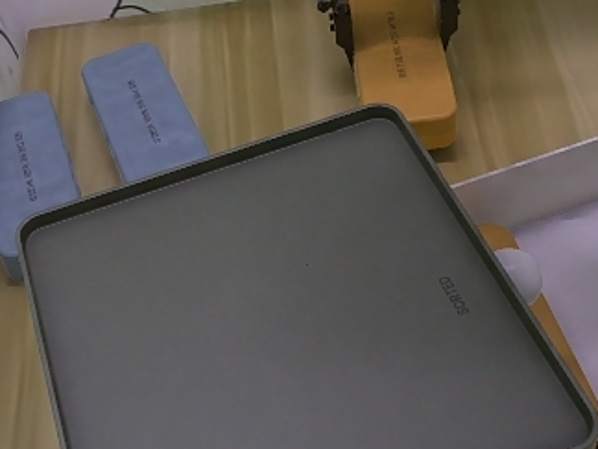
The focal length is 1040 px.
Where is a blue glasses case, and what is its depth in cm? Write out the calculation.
Pixel: (135, 76)
Endpoints: (100, 127), (180, 95)
Span in pixels = √((180 − 100)² + (127 − 95)²) = 86 px
Physical span ≈ 6.7 cm
Depth = focal length × physical span ÷ span in pixels = 1040 × 6.7 ÷ 86 = 81.0 cm
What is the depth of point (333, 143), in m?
0.521
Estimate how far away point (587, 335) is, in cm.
56.6
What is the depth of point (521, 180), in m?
0.593
